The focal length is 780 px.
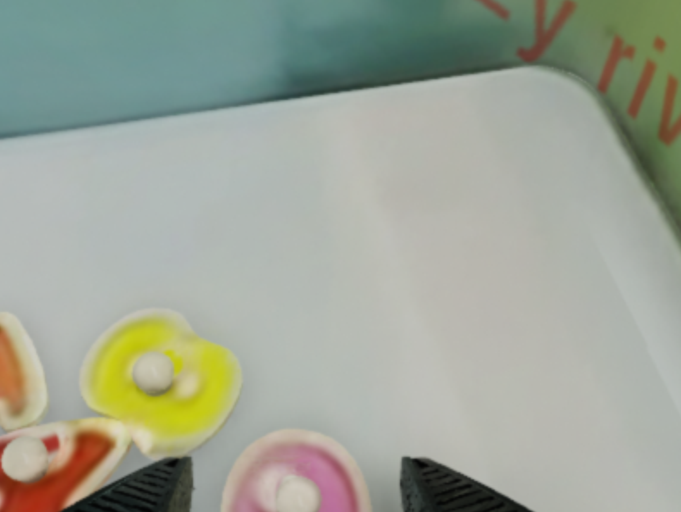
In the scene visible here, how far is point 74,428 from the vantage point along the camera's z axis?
21.2 cm

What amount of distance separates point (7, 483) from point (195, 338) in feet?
0.209

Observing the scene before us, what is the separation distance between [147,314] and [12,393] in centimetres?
4.4

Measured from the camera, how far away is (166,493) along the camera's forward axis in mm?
156

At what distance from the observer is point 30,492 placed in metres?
0.202

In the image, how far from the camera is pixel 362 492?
0.677 ft

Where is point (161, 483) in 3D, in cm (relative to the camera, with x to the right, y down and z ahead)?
(-3.7, 4.7, 16.0)

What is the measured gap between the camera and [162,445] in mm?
211

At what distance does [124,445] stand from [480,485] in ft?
0.324

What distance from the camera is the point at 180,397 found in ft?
0.718

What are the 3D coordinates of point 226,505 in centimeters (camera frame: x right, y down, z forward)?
(-3.0, 6.5, 20.2)

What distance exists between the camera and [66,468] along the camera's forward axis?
206mm

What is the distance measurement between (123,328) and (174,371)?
2.2cm

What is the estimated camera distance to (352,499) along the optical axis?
20.5 cm

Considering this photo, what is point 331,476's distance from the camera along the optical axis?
0.683ft

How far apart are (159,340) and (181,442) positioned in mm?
33

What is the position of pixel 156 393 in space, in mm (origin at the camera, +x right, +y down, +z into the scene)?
(-52, 39, 218)
